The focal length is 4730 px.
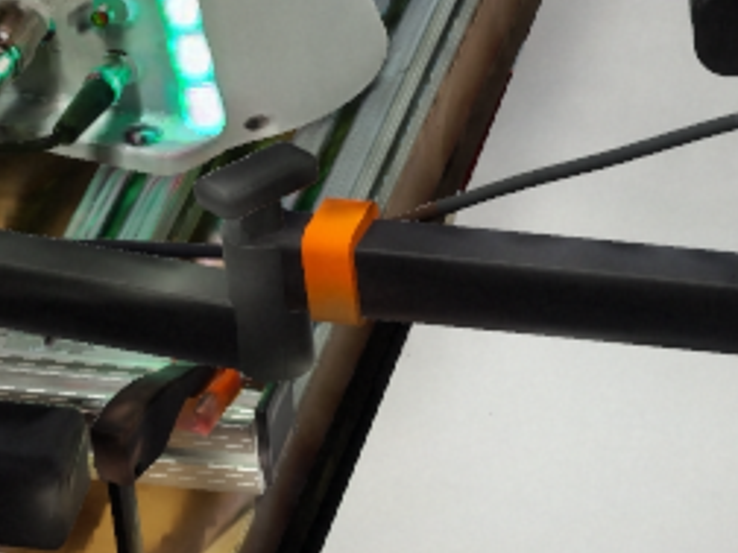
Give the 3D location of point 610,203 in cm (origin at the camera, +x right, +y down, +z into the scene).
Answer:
(10.5, -3.2, 205.7)

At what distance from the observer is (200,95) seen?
1984 millimetres

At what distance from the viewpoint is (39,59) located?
2.02 m

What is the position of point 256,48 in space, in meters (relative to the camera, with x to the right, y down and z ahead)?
(-0.047, -0.096, 1.990)

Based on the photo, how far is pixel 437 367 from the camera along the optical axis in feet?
6.46

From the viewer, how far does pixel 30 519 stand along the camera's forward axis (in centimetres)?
183.5

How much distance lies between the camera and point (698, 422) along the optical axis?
6.304 ft

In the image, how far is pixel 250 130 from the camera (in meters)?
2.00

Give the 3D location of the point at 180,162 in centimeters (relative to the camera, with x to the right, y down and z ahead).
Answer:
(-7.9, -4.8, 199.0)

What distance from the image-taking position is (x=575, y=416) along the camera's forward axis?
6.337 feet

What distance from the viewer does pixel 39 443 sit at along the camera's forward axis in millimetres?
1833

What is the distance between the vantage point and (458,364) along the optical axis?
196.8 cm
